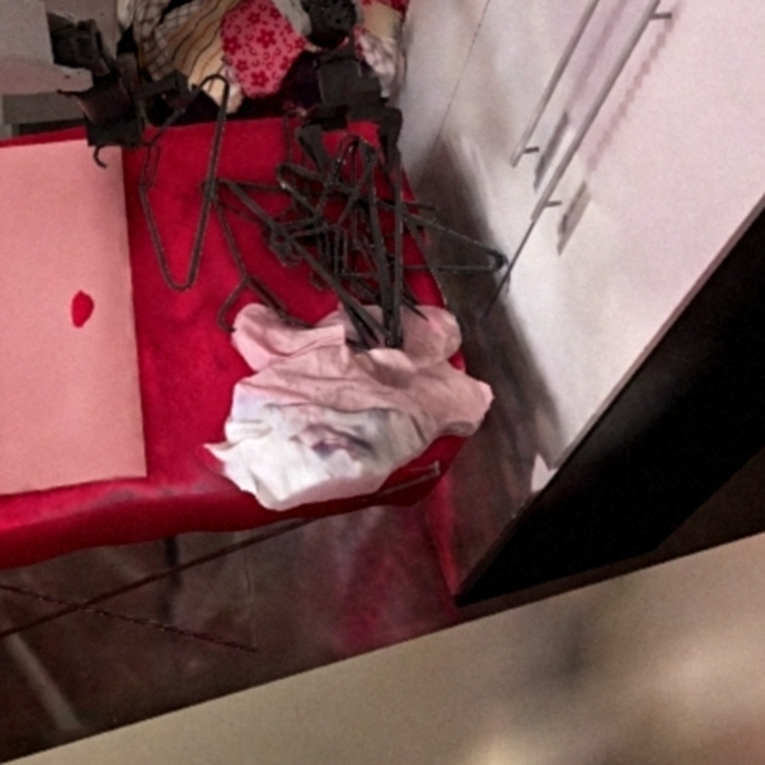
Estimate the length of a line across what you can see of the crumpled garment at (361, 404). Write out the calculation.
Actual span: about 35.2 cm
Edge pixels: (233, 407), (491, 402)
Apparent span = sqrt((491 - 233)^2 + (407 - 402)^2) = 258 px
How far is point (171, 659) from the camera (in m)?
2.318
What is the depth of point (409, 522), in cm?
256.8
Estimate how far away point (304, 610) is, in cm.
242.5
